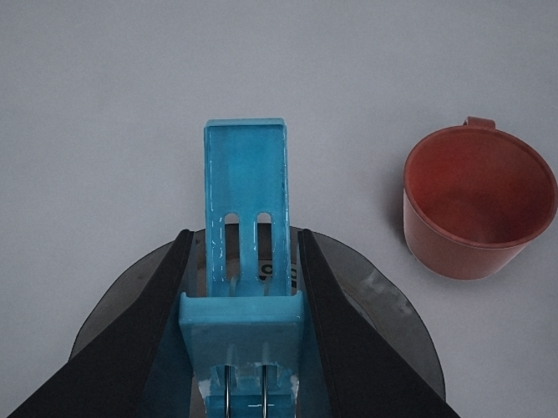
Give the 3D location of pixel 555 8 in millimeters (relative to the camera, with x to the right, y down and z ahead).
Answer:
(155, -112, 379)

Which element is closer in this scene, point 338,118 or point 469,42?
point 338,118

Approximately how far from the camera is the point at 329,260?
0.199m

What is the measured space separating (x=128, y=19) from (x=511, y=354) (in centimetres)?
26.1

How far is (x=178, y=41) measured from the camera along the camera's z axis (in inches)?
14.20

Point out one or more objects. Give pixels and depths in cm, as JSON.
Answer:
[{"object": "red cup", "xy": [487, 194], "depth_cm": 29.3}, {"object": "blue slotted strip", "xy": [244, 403], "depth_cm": 16.4}]

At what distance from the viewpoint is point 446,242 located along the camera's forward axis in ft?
0.809

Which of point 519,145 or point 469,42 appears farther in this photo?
point 469,42

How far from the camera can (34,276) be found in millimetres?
278

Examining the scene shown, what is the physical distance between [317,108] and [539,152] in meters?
0.108

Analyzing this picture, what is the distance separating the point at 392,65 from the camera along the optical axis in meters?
0.352

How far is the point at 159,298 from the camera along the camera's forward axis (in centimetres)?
11.4

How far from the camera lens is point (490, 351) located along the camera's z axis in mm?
262

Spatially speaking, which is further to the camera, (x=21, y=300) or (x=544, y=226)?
(x=21, y=300)

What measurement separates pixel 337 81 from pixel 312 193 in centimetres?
7.3

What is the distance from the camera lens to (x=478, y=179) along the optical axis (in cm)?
29.0

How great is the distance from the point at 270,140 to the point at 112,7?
0.237 m

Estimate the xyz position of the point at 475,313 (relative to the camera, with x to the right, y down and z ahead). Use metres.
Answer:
(0.080, 0.042, 0.272)
